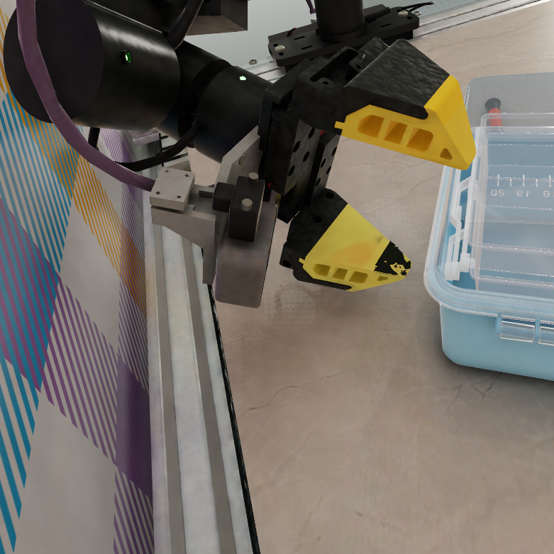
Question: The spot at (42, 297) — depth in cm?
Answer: 28.0 centimetres

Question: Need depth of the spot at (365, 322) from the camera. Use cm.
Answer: 32.5 centimetres

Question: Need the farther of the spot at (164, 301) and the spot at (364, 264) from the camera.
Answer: The spot at (164, 301)

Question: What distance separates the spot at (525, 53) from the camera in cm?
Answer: 52.9 centimetres

